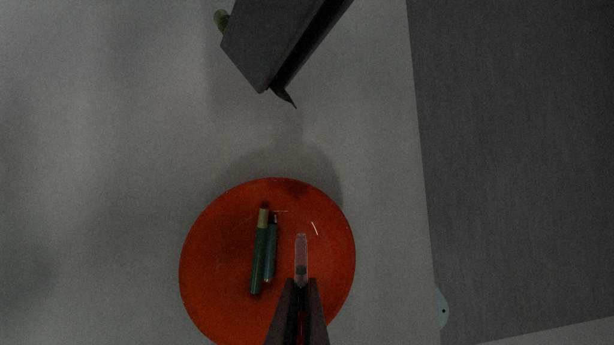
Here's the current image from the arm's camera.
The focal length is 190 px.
How far would I have to move to get from point <547, 214> to the teal pen cap at <265, 275> in a straight line? Tell me briefly.

Approximately 194.5 cm.

Checking: how far is the green pen barrel at <262, 227> from my camera right now? Tell me briefly.

Roughly 18.6 cm.

What's the depth to the teal pen cap at <265, 275>? Tell me briefly.

That's 19.0 cm.

